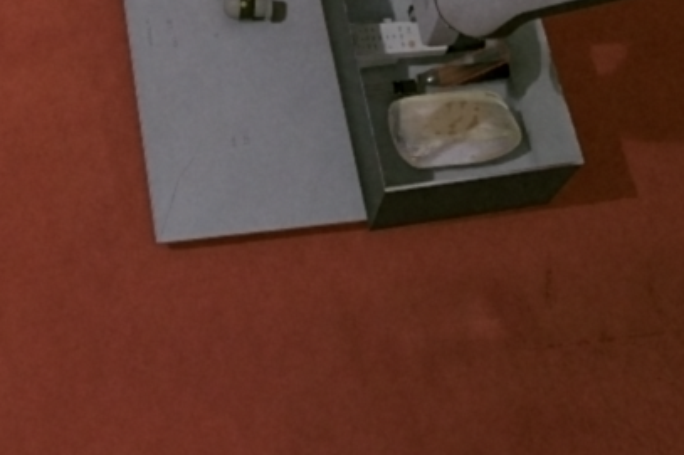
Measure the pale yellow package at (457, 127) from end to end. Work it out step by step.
Physical size ≈ 15.8 cm
Edge pixels: (391, 134), (515, 122)
Size in the image = √((515 - 391)² + (134 - 122)²) = 125 px
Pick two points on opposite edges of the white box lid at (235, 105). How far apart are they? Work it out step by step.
Physical size ≈ 24.7 cm
Edge pixels: (139, 118), (339, 91)
Size in the image = √((339 - 139)² + (118 - 91)²) = 202 px
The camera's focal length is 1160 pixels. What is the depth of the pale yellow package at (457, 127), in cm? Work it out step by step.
Depth = focal length × physical size / size in the image = 1160 × 15.8 / 125 = 146.6 cm
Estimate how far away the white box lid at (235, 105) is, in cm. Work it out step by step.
Depth = focal length × physical size / size in the image = 1160 × 24.7 / 202 = 141.8 cm
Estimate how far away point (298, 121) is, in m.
1.416
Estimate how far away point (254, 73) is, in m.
1.438
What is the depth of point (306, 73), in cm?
144.7
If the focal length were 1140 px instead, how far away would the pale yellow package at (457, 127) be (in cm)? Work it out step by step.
Depth = focal length × physical size / size in the image = 1140 × 15.8 / 125 = 144.1 cm
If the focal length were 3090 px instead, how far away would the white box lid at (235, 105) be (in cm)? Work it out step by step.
Depth = focal length × physical size / size in the image = 3090 × 24.7 / 202 = 377.8 cm
